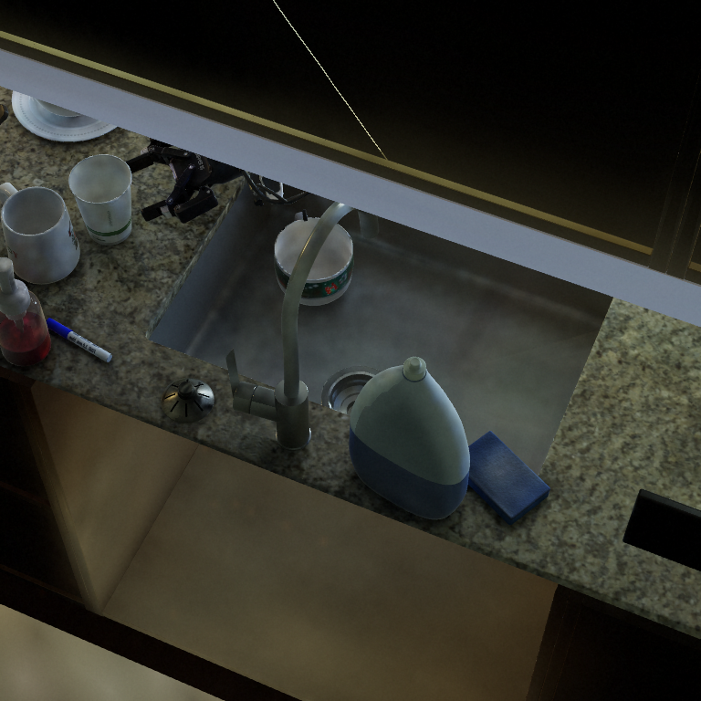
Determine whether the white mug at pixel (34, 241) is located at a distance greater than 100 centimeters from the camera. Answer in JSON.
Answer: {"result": true}
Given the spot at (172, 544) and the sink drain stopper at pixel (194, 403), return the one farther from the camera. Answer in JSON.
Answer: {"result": "spot at (172, 544)"}
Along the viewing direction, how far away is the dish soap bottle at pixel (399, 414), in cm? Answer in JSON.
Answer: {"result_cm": 171}
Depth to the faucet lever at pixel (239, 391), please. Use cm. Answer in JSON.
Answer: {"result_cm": 188}
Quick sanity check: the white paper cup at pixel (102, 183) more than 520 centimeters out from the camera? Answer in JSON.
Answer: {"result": false}
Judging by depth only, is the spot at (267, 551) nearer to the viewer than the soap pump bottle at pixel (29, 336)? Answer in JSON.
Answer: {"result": false}
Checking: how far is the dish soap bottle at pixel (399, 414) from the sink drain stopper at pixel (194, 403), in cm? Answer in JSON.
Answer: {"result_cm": 35}
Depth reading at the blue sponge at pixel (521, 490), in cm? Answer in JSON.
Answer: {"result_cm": 187}
